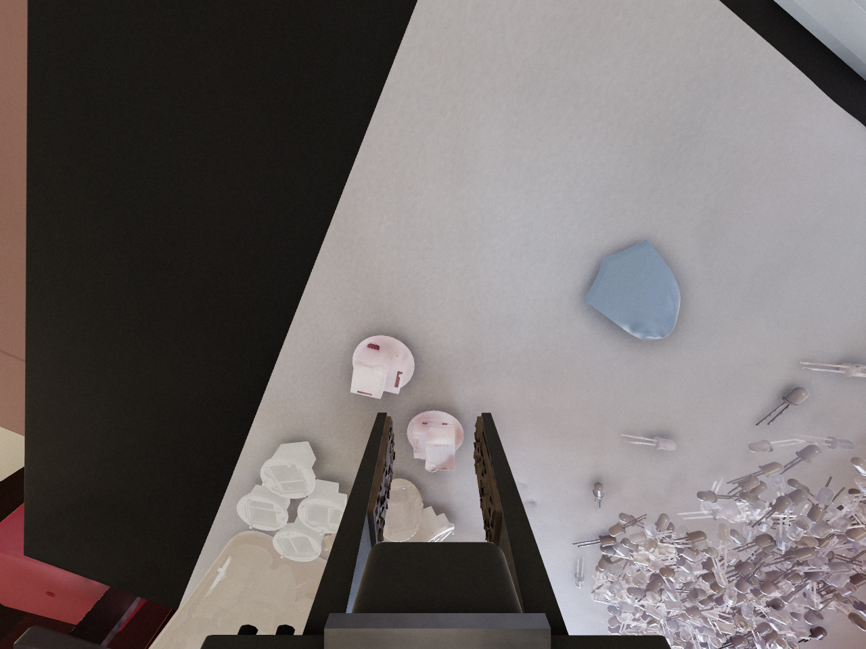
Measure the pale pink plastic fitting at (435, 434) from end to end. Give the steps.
True size ≈ 2.9 cm
Opposite edges: (435, 411), (435, 471)
Apparent size = 471 - 411 = 60 px
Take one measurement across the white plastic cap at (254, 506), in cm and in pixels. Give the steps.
True size ≈ 2.8 cm
Opposite edges: (237, 504), (286, 510)
Apparent size = √((286 - 237)² + (510 - 504)²) = 49 px
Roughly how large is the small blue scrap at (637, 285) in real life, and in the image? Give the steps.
True size ≈ 3.7 cm
Opposite edges: (602, 260), (677, 315)
Apparent size = √((677 - 602)² + (315 - 260)²) = 93 px
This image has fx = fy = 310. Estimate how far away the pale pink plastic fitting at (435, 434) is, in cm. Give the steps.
Distance = focal length · true size / apparent size = 310 · 2.9 / 60 = 15.0 cm
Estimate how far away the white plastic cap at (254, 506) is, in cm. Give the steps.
Distance = focal length · true size / apparent size = 310 · 2.8 / 49 = 17.7 cm
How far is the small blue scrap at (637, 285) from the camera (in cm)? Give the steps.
Distance = focal length · true size / apparent size = 310 · 3.7 / 93 = 12.3 cm
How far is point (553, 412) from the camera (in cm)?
15.7
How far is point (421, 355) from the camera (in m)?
0.149
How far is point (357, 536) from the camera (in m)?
0.088
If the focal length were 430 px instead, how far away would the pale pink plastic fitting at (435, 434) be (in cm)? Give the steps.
Distance = focal length · true size / apparent size = 430 · 2.9 / 60 = 20.8 cm
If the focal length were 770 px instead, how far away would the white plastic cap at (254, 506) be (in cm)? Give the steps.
Distance = focal length · true size / apparent size = 770 · 2.8 / 49 = 44.0 cm
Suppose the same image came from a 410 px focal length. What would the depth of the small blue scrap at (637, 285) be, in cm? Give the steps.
Distance = focal length · true size / apparent size = 410 · 3.7 / 93 = 16.3 cm
